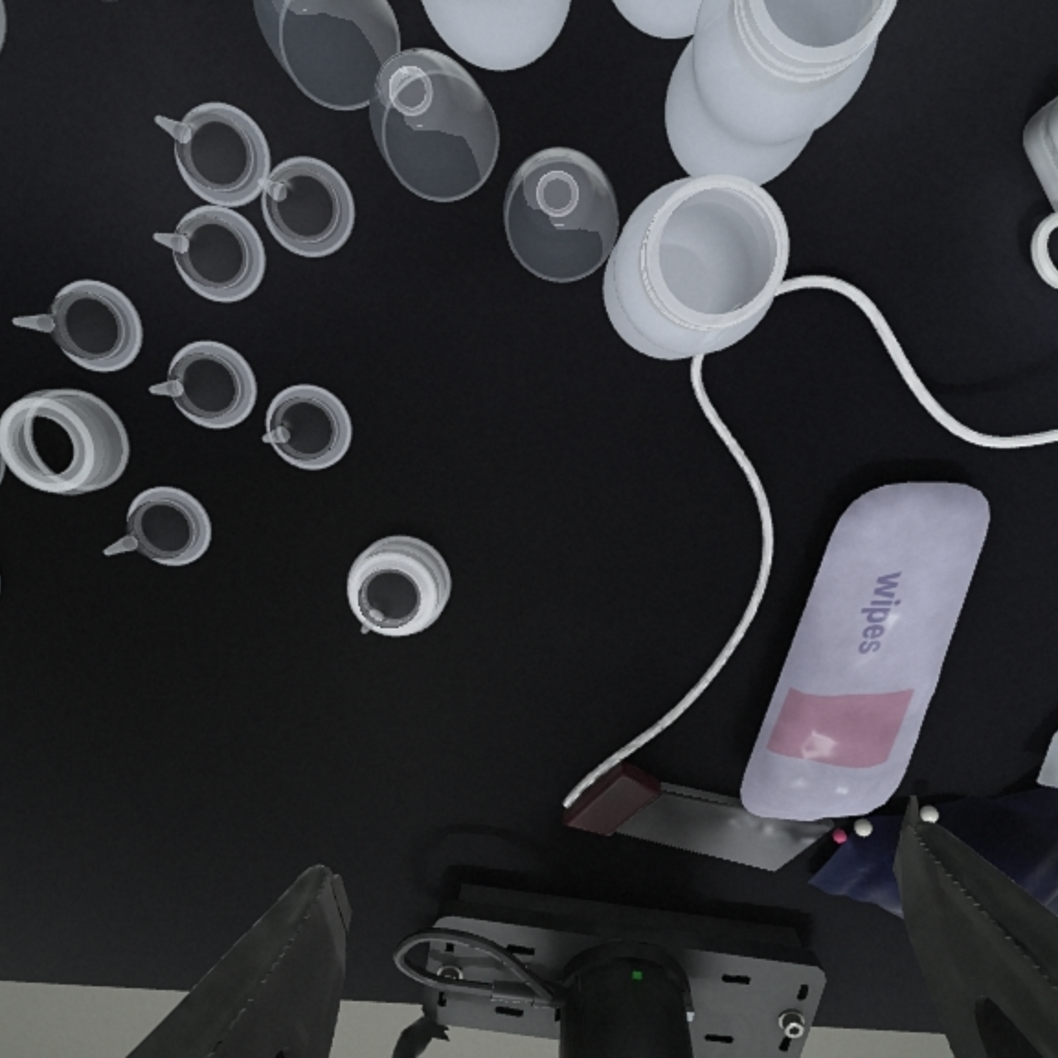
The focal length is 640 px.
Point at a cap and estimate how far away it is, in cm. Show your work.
Pixel: (423, 118)
Edges: (392, 57), (473, 192)
Size in the image = sqrt((473 - 392)^2 + (192 - 57)^2) = 157 px
Real size: about 5.2 cm
Depth = focal length * real size / size in the image = 640 * 5.2 / 157 = 21.2 cm
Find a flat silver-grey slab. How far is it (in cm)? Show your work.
Pixel: (748, 834)
Edges: (641, 809), (808, 846)
Size in the image = sqrt((808 - 641)^2 + (846 - 809)^2) = 171 px
Real size: about 8.7 cm
Depth = focal length * real size / size in the image = 640 * 8.7 / 171 = 32.6 cm
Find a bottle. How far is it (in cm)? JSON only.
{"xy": [682, 292], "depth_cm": 26.2}
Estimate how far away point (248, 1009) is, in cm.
6.7
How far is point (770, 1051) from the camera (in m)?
0.337
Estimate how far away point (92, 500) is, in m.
0.285
